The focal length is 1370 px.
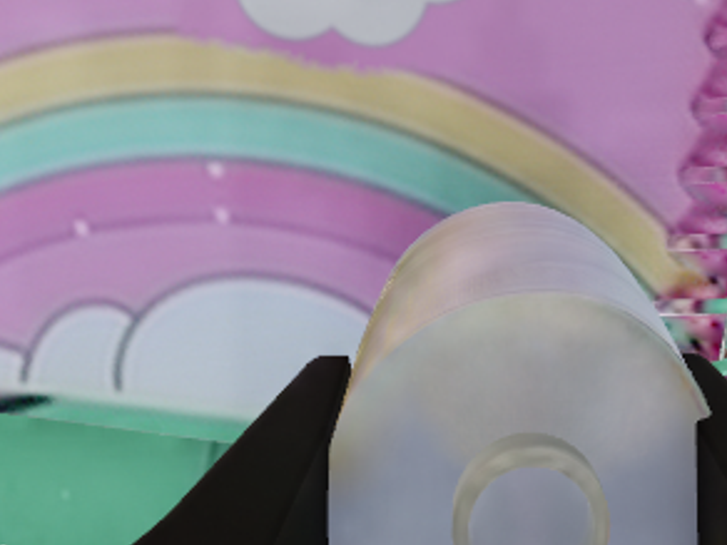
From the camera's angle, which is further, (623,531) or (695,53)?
(695,53)

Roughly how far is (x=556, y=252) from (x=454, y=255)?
0.011 meters

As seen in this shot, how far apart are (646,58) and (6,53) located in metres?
0.074

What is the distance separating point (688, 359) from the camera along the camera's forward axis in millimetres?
108

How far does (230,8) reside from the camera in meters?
0.159

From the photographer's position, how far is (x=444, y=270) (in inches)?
4.43

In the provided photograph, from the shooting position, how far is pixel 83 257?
0.553 ft

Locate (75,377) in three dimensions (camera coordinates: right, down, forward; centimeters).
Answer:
(-3.5, 1.3, 17.3)

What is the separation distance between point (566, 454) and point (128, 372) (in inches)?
3.61

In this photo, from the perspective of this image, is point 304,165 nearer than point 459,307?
No

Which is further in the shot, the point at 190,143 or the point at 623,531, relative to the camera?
the point at 190,143

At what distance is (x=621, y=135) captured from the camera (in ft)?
0.521

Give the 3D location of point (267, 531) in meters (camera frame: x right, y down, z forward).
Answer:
(-0.005, 0.015, 0.080)

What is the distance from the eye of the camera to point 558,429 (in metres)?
0.094

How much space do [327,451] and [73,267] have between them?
80 millimetres

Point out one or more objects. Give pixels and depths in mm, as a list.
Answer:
- white thread spool (521,531): 103 mm

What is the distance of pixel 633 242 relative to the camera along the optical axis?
16.2 centimetres

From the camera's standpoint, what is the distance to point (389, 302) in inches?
4.64
